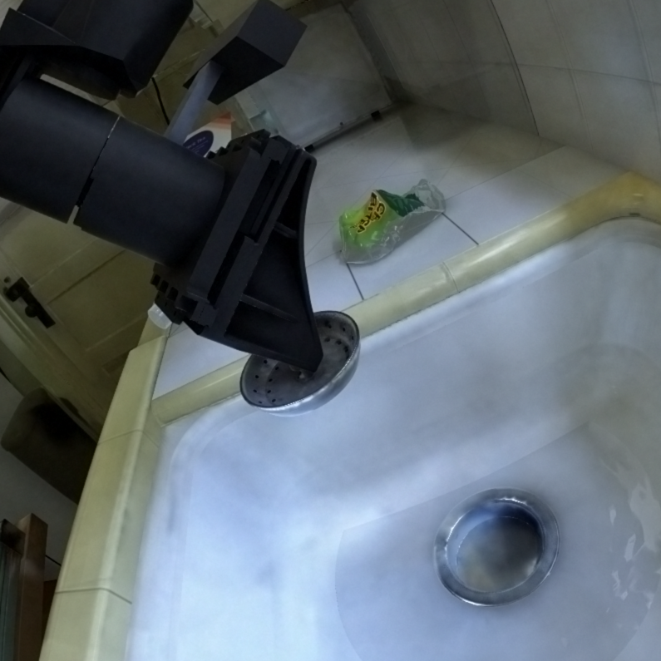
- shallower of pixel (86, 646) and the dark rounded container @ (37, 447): pixel (86, 646)
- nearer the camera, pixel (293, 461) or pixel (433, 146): pixel (293, 461)
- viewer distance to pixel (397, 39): 28.3 in
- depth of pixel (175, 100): 45.1 in
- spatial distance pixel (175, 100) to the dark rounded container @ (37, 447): 50.9 in
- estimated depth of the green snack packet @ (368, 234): 16.2 in
